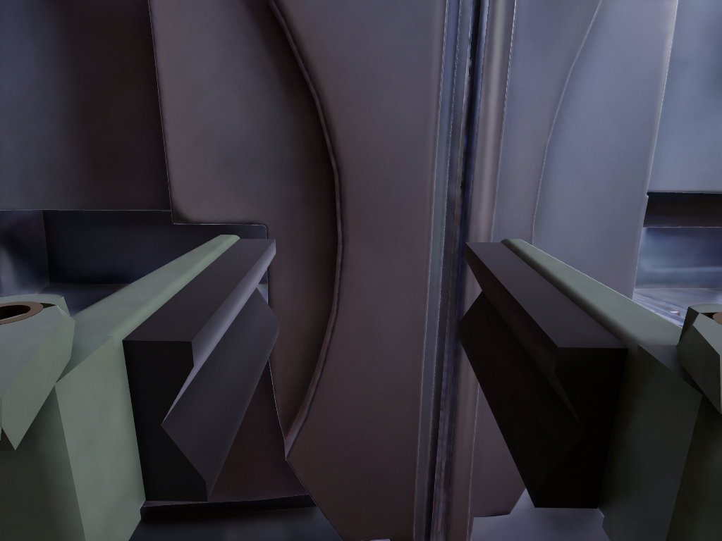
### What left-right and up-down translation of the end effector aligns it with the spot at x=615, y=58, leaving depth alone (cm)? No need to be exact. Just the number. Positive means right and up.
[8, 6]

### Depth reading at the spot at x=615, y=58 (cm)? No need to be exact. Just the number.
15

### Could you work out how far sideways the hand must move to line up with the spot at x=603, y=539 (cm)? No need to be exact. Just the number. Positive means right.
11

### What forward advance puts the fingertips level with the spot at x=603, y=539 (cm)? No need to be exact. Just the number.
7

